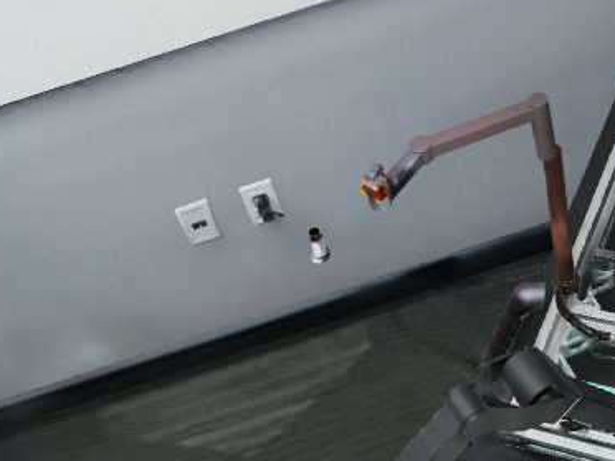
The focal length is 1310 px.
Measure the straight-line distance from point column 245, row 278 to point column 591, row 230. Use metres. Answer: 1.08
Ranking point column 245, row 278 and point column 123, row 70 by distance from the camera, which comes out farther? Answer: point column 245, row 278
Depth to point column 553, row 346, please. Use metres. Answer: 1.94
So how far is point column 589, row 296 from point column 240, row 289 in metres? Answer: 1.17
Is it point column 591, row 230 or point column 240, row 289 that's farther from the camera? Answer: point column 240, row 289
